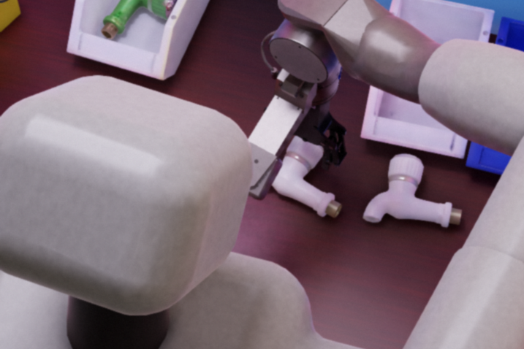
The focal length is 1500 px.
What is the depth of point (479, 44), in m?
1.315
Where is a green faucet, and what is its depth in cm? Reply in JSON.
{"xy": [133, 0], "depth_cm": 181.2}
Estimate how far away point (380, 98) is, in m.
1.758
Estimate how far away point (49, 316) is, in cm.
107.4
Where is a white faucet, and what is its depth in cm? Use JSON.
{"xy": [406, 207], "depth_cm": 167.7}
